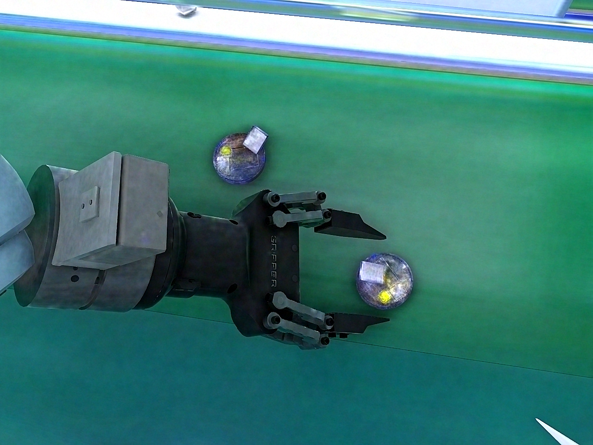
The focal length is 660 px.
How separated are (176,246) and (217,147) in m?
0.192

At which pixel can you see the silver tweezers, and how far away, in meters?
(562, 438), 0.364 meters

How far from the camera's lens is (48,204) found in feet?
1.107

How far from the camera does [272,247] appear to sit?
1.384 feet

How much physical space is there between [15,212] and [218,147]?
0.796ft

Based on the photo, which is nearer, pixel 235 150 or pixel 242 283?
pixel 242 283

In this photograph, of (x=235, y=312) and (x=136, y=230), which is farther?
(x=235, y=312)

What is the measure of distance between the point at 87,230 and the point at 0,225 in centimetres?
4.1

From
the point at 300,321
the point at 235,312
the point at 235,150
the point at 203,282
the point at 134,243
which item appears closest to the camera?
the point at 134,243

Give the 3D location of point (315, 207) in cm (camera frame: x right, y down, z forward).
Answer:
(1.3, -1.0, 45.9)

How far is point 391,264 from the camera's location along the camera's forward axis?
19.65 inches

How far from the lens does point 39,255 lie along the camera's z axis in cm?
34.4

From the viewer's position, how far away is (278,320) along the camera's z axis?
403mm

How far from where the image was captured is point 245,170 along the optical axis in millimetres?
529

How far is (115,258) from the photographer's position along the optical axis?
0.305 meters

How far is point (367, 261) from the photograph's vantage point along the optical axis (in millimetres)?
502

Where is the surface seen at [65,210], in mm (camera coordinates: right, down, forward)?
(-110, -6, 317)

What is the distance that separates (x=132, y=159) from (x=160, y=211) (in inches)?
1.02
